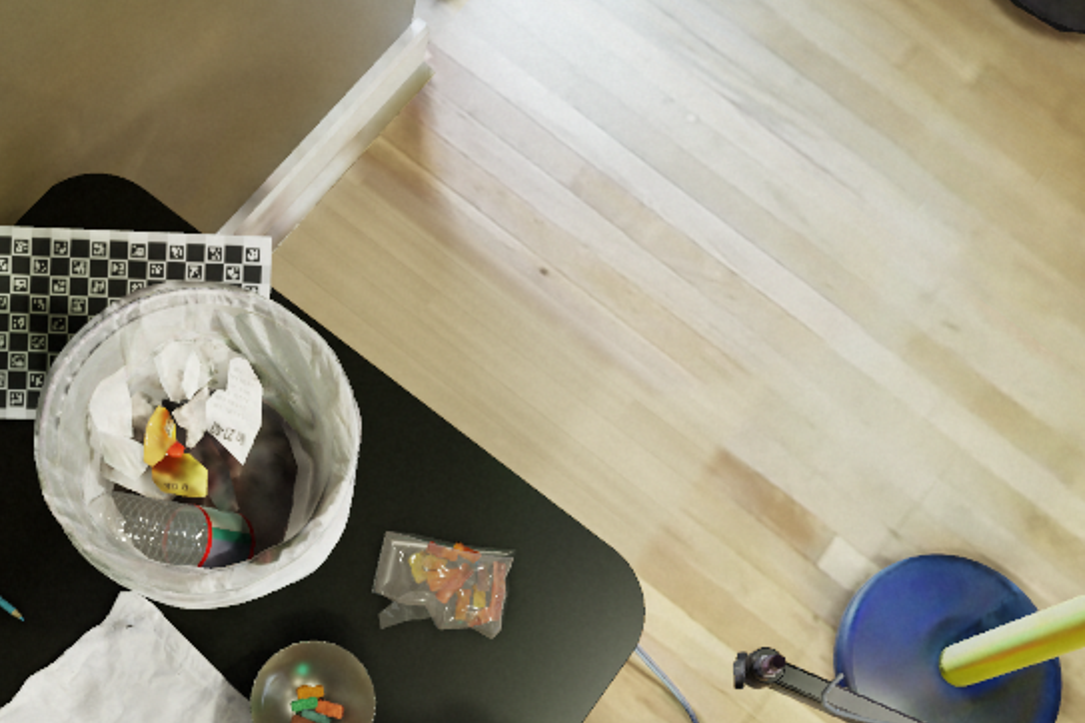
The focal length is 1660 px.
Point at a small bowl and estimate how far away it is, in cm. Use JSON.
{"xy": [348, 676], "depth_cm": 165.6}
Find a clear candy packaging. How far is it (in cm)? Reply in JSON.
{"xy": [448, 568], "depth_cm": 170.2}
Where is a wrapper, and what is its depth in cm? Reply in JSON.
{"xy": [186, 480], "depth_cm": 152.3}
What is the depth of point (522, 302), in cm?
262.8
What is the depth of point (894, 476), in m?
2.61
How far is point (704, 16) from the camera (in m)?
2.84
